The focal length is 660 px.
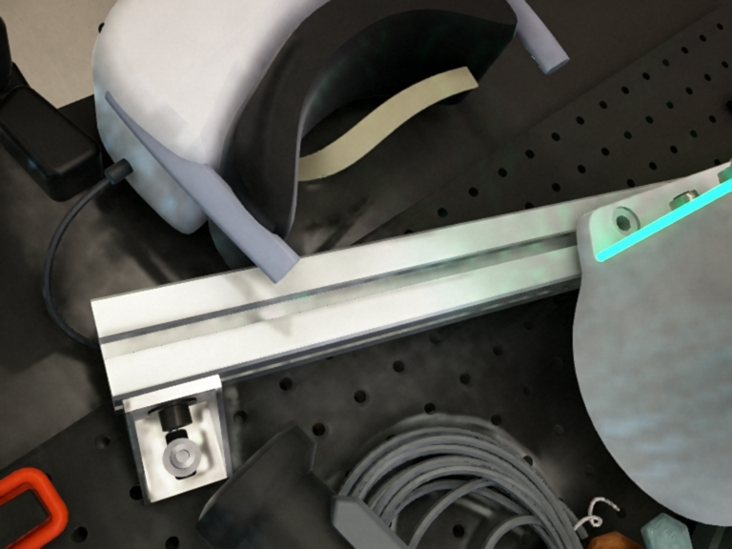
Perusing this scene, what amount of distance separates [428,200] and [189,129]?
150 mm

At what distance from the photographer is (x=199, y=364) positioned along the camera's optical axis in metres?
0.25

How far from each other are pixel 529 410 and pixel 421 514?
79 mm

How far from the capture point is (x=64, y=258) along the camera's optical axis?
304 mm

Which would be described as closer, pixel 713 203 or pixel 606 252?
pixel 713 203

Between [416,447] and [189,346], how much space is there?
0.367 feet

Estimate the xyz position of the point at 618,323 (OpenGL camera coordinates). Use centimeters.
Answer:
(11.0, -2.1, -29.0)

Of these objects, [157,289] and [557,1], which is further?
[557,1]

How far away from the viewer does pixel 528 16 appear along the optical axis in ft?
1.12

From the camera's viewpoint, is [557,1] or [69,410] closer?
[69,410]

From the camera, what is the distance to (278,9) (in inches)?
11.30

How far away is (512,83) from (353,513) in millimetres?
301

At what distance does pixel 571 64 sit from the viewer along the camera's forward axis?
0.45 m

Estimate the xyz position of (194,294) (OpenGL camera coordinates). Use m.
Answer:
(-0.068, -0.008, -0.263)

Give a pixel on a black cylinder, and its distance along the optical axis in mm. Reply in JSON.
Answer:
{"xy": [320, 518], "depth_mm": 239}

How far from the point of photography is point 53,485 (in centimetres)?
26.1

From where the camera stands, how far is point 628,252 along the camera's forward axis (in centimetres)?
29.7

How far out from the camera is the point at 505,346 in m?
0.35
